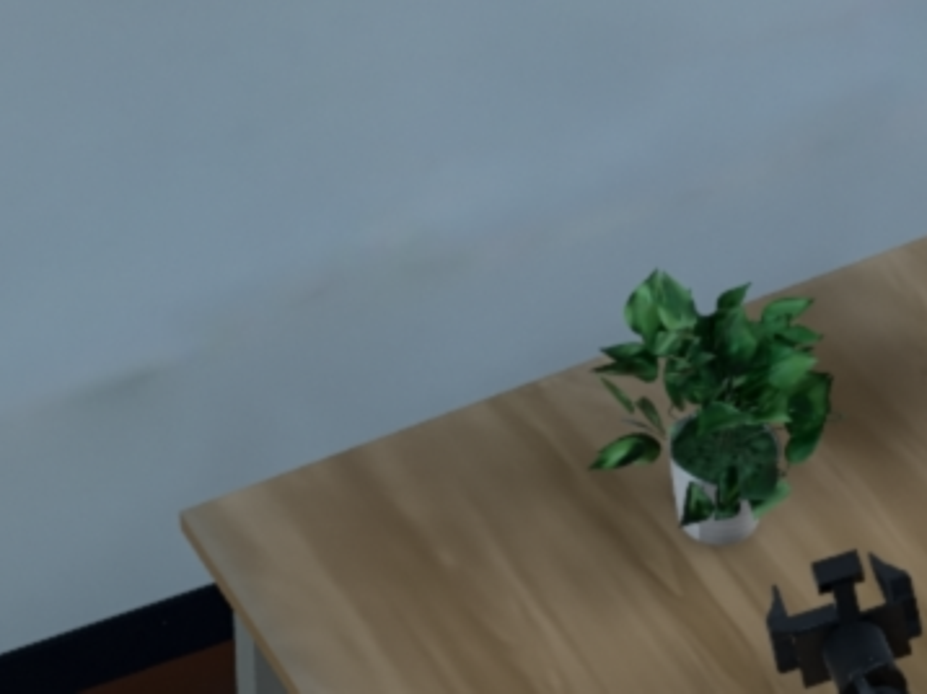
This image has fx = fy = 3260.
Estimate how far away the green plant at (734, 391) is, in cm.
313.9
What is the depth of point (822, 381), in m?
3.116
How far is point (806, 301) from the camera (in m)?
3.114
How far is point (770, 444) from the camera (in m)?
3.120
